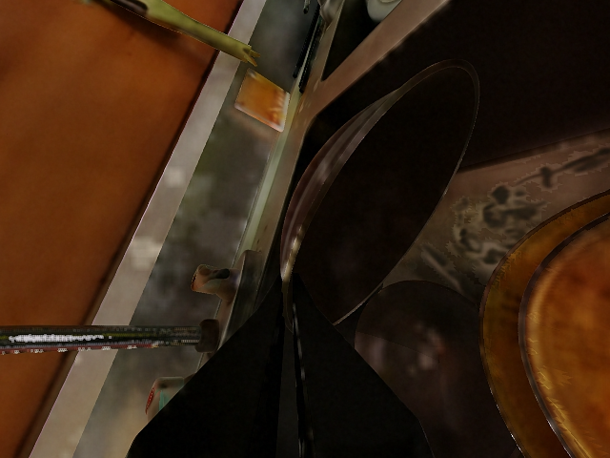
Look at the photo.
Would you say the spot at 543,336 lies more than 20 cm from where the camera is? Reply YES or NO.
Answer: NO.
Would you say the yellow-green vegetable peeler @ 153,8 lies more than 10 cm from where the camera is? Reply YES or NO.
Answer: YES.
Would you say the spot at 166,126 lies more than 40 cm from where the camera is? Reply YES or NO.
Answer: NO.
